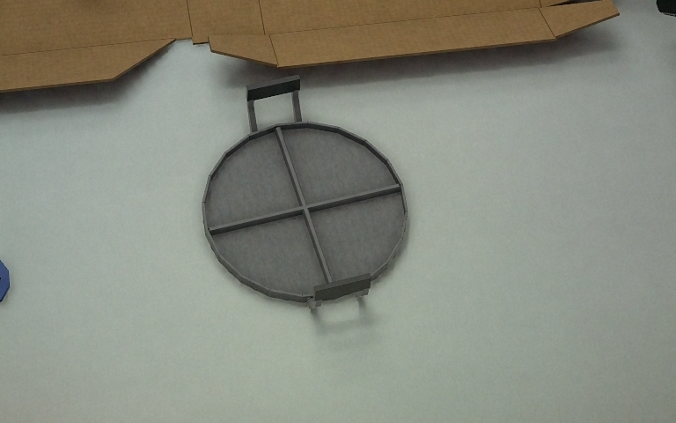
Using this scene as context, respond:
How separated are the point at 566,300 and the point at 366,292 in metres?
0.169

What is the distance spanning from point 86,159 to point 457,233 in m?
0.315

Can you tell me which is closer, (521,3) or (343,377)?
(343,377)

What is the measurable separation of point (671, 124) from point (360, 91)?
0.882 feet

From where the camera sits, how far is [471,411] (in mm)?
1624

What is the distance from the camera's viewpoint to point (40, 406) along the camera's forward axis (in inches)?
63.25

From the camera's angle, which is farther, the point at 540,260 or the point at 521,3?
the point at 521,3

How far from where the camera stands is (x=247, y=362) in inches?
64.41

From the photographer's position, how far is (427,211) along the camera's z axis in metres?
1.718

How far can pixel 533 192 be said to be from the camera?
173.3cm

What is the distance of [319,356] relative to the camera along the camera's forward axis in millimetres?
1642

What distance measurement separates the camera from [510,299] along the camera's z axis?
5.507ft

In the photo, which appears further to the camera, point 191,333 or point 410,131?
point 410,131

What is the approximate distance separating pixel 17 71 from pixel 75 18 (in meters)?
0.082

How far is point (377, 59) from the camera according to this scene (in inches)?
70.71

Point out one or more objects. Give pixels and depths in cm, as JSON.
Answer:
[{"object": "pan", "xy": [275, 196], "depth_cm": 171.4}]

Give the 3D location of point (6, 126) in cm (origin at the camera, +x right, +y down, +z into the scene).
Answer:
(-27.9, -7.2, 174.0)

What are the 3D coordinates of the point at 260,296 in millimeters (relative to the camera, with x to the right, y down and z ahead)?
(-62, 69, 1668)
